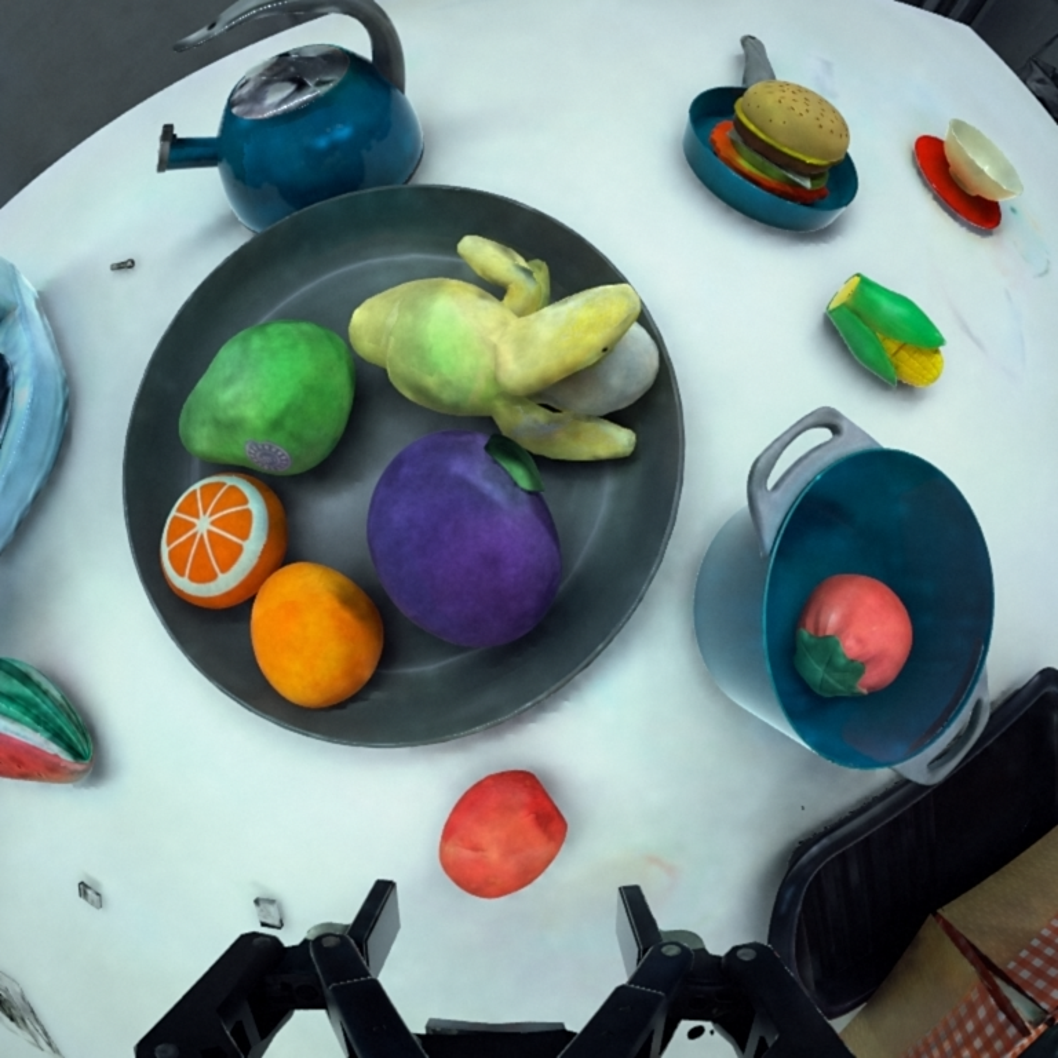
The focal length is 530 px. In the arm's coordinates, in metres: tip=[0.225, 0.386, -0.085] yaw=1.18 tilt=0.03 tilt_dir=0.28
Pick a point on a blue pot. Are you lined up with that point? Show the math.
Blue pot: pixel (860, 488)
Spot straight below the gripper: (508, 880)
Gap right in the image ≈ 0.152 m
Gap up in the image ≈ 0.149 m
Image right, in the arm's axes = (cos(yaw), sin(yaw)) = (cos(1.18), sin(1.18)) = (0.381, 0.925)
Image up, in the arm's axes = (-sin(yaw), cos(yaw)) = (-0.925, 0.381)
Move = gap right · image right + gap up · image up = 0.152 · (0.381, 0.925) + 0.149 · (-0.925, 0.381) = (-0.080, 0.197) m
Target = tip + move = (0.225, 0.386) + (-0.080, 0.197) = (0.145, 0.583) m
Length of the move = √((-0.080)² + 0.197²) = 0.213 m
Lined up (within 0.02 m)? 0.213 ≥ 0.02, so no
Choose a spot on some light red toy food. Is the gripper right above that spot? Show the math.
Light red toy food: pixel (486, 832)
Spot straight below the gripper: (508, 880)
Gap right in the image ≈ -0.009 m
Gap up in the image ≈ 0.018 m
Image right, in the arm's axes = (cos(yaw), sin(yaw)) = (cos(1.18), sin(1.18)) = (0.381, 0.925)
Image up, in the arm's axes = (-sin(yaw), cos(yaw)) = (-0.925, 0.381)
Move = gap right · image right + gap up · image up = -0.009 · (0.381, 0.925) + 0.018 · (-0.925, 0.381) = (-0.020, -0.001) m
Target = tip + move = (0.225, 0.386) + (-0.020, -0.001) = (0.205, 0.385) m
Length of the move = √((-0.020)² + (-0.001)²) = 0.02002 m
Lined up (within 0.02 m)? 0.02002 ≥ 0.02, so no
